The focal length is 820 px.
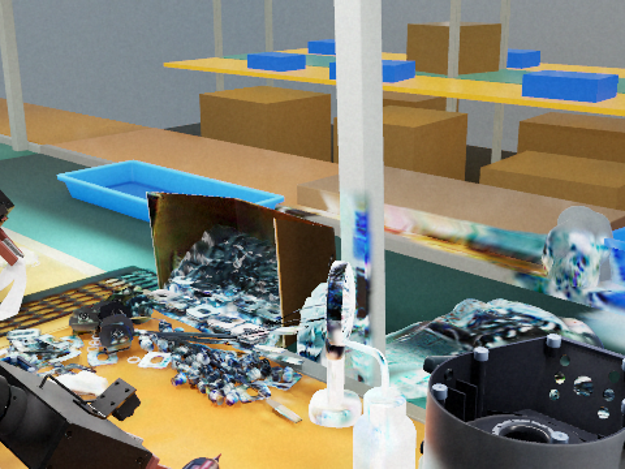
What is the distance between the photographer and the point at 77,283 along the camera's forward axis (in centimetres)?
147.6

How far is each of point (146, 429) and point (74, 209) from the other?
1162mm

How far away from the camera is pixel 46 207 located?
2073 mm

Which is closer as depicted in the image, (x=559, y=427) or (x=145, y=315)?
(x=559, y=427)

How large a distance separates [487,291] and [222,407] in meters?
0.637

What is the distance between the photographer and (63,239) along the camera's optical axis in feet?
5.979

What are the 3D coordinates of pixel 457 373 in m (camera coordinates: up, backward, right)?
(-0.088, -0.528, 0.092)

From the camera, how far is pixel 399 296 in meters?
1.488

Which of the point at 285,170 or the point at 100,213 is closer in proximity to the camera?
the point at 100,213

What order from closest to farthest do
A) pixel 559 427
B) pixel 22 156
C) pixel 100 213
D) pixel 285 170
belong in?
1. pixel 559 427
2. pixel 100 213
3. pixel 285 170
4. pixel 22 156

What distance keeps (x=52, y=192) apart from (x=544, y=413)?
1.902 meters

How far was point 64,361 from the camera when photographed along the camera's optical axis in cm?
118.9

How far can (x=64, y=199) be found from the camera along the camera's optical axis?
2145 millimetres

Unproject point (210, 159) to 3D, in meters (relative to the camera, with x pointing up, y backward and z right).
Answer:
(0.229, -2.502, -0.313)

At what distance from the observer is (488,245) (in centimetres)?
164.3

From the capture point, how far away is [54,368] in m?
1.169

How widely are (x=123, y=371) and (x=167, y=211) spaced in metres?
0.358
